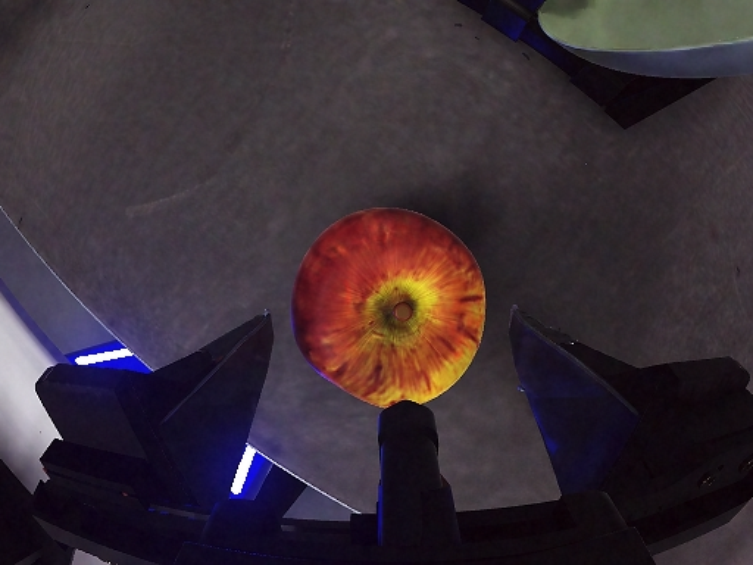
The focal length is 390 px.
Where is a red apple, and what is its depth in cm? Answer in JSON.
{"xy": [389, 312], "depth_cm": 12.3}
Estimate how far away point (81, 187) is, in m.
0.176
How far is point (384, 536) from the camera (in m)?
0.039
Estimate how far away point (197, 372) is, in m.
0.088
